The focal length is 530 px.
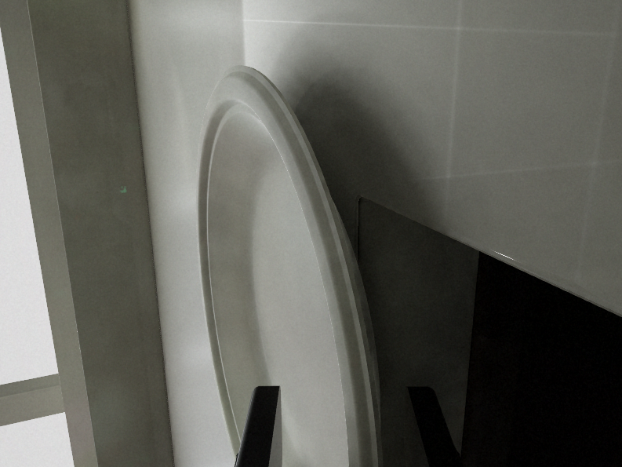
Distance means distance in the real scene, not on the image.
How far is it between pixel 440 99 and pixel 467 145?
10mm

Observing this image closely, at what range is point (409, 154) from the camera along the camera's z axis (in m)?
0.096

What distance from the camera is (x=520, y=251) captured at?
0.073 metres

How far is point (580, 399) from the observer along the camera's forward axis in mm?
151

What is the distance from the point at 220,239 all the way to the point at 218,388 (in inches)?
2.38

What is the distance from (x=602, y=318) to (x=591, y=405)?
0.094 ft

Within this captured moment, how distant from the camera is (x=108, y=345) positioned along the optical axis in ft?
2.383

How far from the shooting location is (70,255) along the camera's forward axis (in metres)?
0.676

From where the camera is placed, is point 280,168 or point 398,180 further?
point 280,168

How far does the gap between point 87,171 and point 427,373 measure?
0.608 metres

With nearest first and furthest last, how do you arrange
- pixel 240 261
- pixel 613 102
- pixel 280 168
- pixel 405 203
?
pixel 613 102
pixel 405 203
pixel 280 168
pixel 240 261

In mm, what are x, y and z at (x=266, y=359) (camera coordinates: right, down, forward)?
(-17, 49, 206)

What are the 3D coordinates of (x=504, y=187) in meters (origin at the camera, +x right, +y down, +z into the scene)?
(0.028, -0.007, 0.074)

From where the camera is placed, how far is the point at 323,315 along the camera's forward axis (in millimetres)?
142

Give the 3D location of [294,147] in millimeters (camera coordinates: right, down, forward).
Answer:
(-3, -17, 104)

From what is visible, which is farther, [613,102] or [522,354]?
[522,354]

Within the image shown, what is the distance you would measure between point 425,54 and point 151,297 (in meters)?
0.694

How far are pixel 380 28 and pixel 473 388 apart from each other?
0.356 feet

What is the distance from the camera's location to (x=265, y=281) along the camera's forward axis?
19.3 centimetres

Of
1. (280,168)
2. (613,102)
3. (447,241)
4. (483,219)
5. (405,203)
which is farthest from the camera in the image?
(280,168)

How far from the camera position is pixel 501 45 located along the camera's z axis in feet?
0.234

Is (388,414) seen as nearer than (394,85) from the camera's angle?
No

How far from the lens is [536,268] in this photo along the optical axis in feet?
0.230
